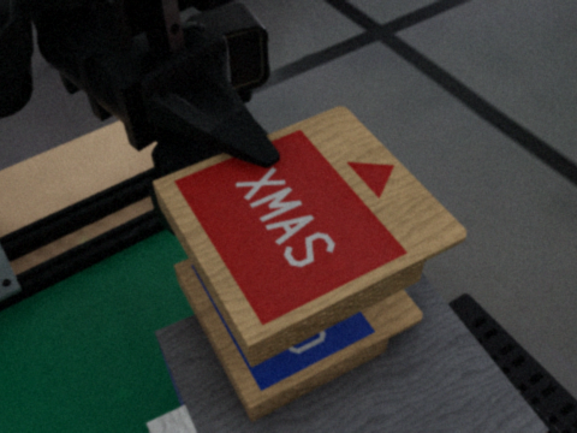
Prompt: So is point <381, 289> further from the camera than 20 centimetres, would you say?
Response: yes

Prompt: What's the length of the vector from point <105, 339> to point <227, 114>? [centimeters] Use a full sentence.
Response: The 3D distance between point <105, 339> and point <227, 114> comes to 30.4 centimetres.

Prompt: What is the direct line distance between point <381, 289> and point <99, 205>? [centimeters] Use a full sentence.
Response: A straight line from point <381, 289> to point <99, 205> would be 42.4 centimetres long.

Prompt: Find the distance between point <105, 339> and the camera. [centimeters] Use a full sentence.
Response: The scene depth at point <105, 339> is 54.8 centimetres.

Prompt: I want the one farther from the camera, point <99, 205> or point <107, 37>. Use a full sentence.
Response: Of point <99, 205> and point <107, 37>, the more remote from the camera is point <99, 205>.

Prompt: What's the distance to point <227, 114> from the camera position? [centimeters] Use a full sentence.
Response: The image puts point <227, 114> at a depth of 33.0 centimetres.

